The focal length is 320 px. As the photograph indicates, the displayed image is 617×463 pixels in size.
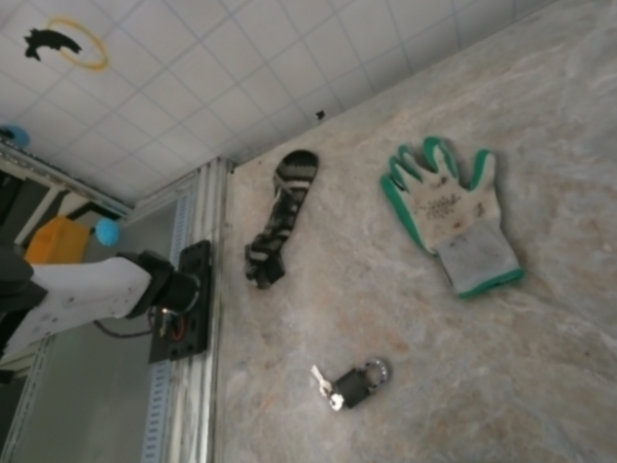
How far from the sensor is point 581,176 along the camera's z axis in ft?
1.103

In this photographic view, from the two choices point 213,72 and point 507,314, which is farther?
point 213,72

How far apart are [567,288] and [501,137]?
7.73 inches

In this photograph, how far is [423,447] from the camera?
0.309 metres

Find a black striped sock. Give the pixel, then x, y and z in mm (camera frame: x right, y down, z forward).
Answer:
(287, 199), at (-34, -52, 516)

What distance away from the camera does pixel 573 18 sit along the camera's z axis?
0.417 meters

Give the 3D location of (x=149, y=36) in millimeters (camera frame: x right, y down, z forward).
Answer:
(-241, -296, 488)

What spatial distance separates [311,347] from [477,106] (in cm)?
39.1

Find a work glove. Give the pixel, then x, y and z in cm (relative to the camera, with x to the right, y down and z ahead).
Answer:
[438,197], at (16.0, -4.2, 39.4)

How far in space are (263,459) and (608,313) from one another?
388mm

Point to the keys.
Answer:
[326,386]

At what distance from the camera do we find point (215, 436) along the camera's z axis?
440mm

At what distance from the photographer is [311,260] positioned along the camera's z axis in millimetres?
468

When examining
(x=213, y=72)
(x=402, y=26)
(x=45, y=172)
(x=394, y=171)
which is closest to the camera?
(x=394, y=171)

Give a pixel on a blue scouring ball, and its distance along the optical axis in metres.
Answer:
(103, 227), 0.763 metres

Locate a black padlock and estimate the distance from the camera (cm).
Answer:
(351, 390), 35.1 cm

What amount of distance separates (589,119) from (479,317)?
254 mm

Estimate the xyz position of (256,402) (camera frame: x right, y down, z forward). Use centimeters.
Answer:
(-6.7, 22.3, 41.8)

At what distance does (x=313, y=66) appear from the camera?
0.552 m

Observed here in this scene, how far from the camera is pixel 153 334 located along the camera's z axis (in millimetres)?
564

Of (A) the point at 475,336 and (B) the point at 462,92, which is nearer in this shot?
(A) the point at 475,336

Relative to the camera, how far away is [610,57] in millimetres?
372
